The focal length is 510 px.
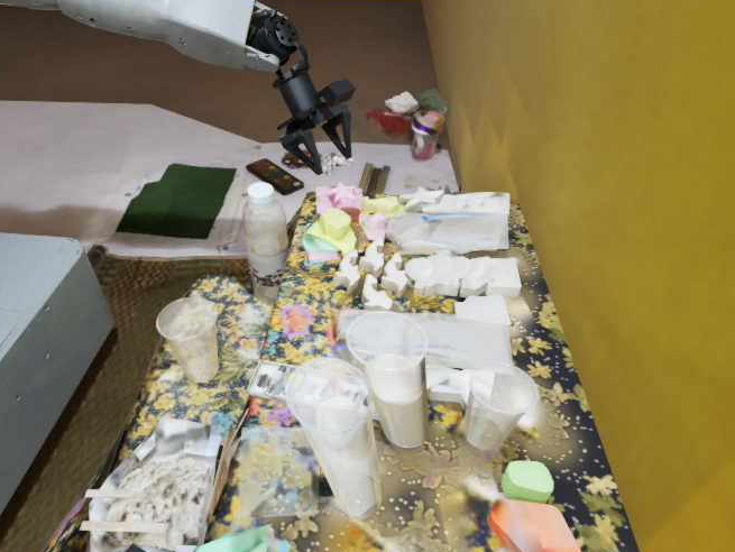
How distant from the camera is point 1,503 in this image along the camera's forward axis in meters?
0.72

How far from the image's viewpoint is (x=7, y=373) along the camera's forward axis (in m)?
0.71

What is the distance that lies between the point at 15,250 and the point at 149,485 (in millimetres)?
529

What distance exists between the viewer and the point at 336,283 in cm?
75.5

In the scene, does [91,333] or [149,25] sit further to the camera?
[91,333]

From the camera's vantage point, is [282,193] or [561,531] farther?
[282,193]

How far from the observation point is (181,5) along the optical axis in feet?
2.46

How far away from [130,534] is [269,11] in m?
0.76

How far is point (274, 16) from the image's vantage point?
0.80m

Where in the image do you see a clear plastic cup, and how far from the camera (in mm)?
(187, 339), 667 mm

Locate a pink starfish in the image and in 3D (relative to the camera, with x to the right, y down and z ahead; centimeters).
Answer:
(323, 195), at (-7.9, -14.3, 90.6)

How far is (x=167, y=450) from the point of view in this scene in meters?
0.67

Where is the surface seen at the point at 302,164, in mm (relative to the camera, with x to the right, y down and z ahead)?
(-206, -353, 1601)

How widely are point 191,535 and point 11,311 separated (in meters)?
0.47

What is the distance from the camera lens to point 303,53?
81.2cm

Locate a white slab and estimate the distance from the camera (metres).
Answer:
(475, 204), 0.877 metres

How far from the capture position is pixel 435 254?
794 mm

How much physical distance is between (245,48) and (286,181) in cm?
72.1

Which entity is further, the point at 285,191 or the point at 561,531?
the point at 285,191

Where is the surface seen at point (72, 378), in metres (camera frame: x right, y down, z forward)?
(-0.517, 0.180, 0.872)
